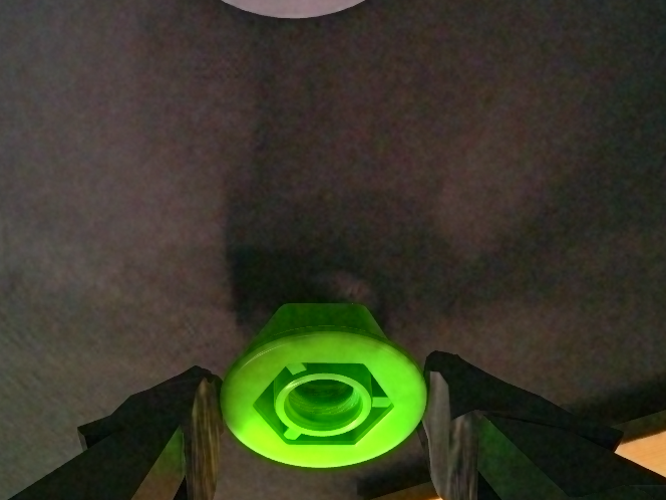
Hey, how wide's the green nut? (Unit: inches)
1.2
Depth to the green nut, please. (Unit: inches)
5.4
